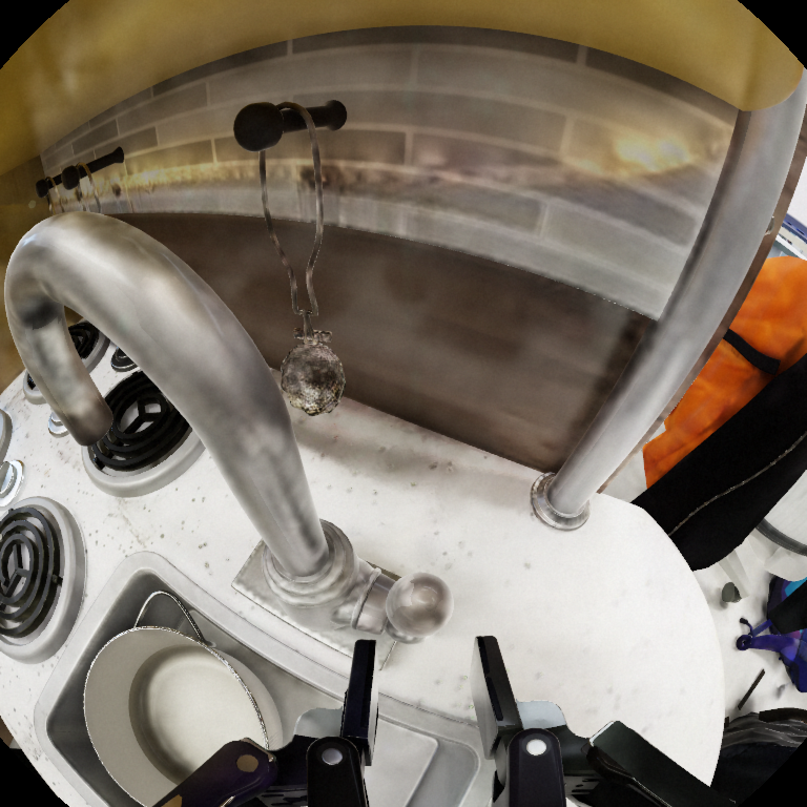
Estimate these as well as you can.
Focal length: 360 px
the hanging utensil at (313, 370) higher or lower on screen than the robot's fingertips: higher
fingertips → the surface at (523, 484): 15.6 cm
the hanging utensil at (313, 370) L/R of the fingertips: left
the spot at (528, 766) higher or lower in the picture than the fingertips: lower
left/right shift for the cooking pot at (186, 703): 16.2 cm to the left
